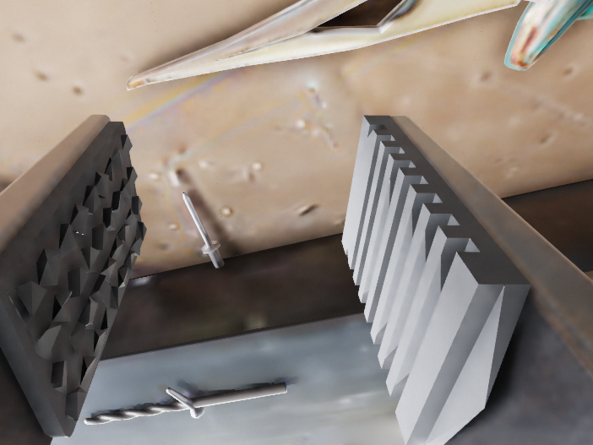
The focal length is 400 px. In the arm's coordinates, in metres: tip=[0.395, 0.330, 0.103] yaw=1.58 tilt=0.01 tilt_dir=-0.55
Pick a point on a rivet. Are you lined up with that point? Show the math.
Rivet: at (218, 262)
Where the gripper would land: (250, 70)
Gap right in the image ≈ -0.013 m
Gap up in the image ≈ -0.075 m
Image right, in the arm's axes = (cos(yaw), sin(yaw)) = (cos(1.58), sin(1.58)) = (-0.009, 1.000)
Image up, in the arm's axes = (-sin(yaw), cos(yaw)) = (-1.000, -0.009)
Move = gap right * image right + gap up * image up = -0.013 * (-0.009, 1.000) + (-0.075) * (-1.000, -0.009) = (0.075, -0.012) m
Target = tip + move = (0.395, 0.330) + (0.075, -0.012) = (0.470, 0.318) m
Length of the move = sqrt(0.075^2 + (-0.012)^2) = 0.076 m
Lined up (within 0.02 m)? 0.076 >= 0.02, so no
